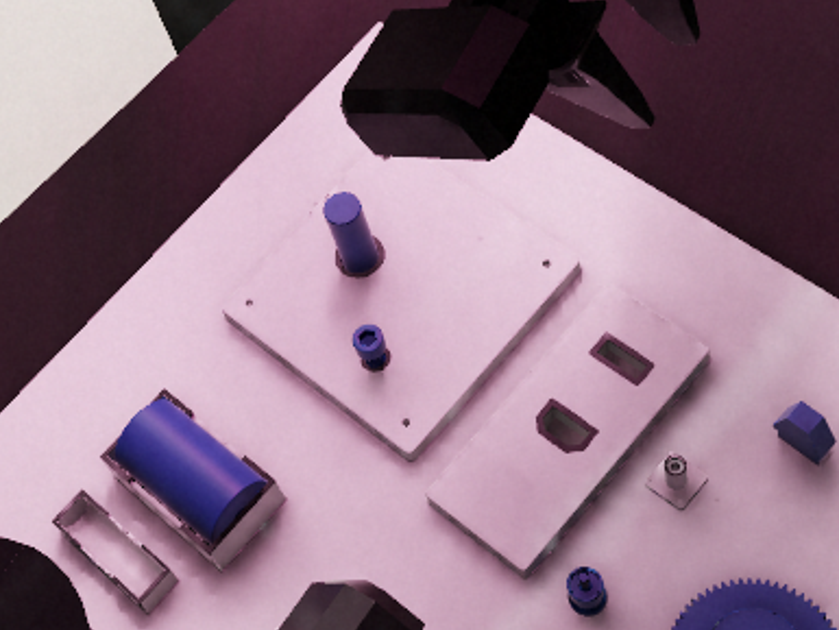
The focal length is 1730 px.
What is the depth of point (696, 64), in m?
0.772
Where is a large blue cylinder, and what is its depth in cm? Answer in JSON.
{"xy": [192, 482], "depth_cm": 68.1}
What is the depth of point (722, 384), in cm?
68.3
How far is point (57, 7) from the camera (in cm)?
155.6
